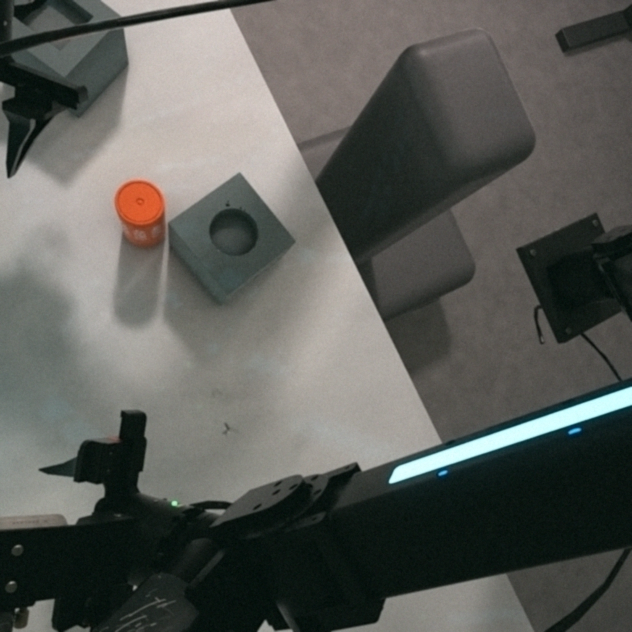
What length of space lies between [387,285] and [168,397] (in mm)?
721

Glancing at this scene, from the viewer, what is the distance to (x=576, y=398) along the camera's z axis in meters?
0.232

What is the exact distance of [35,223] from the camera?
540 millimetres

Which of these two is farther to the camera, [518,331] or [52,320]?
[518,331]

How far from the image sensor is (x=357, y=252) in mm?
930

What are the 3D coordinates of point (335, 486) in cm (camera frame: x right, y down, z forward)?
(1.1, 9.9, 29.4)

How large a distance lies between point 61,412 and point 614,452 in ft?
1.656

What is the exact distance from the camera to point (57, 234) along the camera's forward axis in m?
0.545

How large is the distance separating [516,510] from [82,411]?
0.457 metres

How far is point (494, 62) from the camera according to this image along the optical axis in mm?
605

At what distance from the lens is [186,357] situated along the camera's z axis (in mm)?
564

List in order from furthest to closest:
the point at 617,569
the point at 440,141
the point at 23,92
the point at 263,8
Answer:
the point at 263,8
the point at 440,141
the point at 617,569
the point at 23,92

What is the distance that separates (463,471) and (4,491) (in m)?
0.478

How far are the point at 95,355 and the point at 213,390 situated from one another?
13.1 cm

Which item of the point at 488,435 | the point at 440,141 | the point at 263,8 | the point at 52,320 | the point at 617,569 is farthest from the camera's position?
the point at 263,8

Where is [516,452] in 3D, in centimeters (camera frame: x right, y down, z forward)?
(8.5, 5.8, 21.4)

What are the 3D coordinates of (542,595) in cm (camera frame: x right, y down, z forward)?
(65.7, 81.1, 146.4)

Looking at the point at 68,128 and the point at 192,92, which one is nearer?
the point at 68,128

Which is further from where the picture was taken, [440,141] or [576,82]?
[576,82]

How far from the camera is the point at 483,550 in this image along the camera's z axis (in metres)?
0.223

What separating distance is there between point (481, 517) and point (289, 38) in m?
1.543

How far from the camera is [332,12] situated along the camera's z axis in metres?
1.517

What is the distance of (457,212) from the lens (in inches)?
60.95
